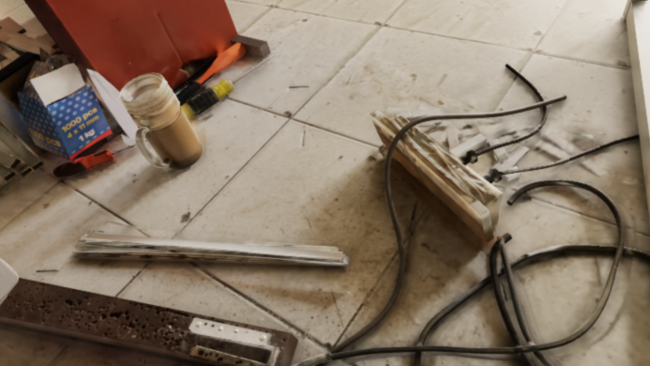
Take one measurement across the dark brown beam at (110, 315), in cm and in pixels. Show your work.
True size ≈ 5.7 cm
Edges: (105, 343), (114, 296)
Size in the image = √((114 − 105)² + (343 − 296)²) = 48 px
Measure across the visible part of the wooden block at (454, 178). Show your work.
True size ≈ 7.3 cm
Edges: (438, 197), (476, 155)
Size in the image = √((476 − 438)² + (197 − 155)²) = 57 px
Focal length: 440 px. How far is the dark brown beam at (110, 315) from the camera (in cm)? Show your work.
Depth = focal length × true size ÷ size in the image = 440 × 5.7 ÷ 48 = 52.2 cm
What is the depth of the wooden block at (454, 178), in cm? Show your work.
Depth = focal length × true size ÷ size in the image = 440 × 7.3 ÷ 57 = 56.4 cm
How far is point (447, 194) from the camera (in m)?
0.54
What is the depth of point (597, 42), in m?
0.74
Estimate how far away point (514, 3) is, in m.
0.86
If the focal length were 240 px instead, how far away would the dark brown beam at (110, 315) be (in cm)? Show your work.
Depth = focal length × true size ÷ size in the image = 240 × 5.7 ÷ 48 = 28.5 cm
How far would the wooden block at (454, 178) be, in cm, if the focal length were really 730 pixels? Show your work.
Depth = focal length × true size ÷ size in the image = 730 × 7.3 ÷ 57 = 93.5 cm
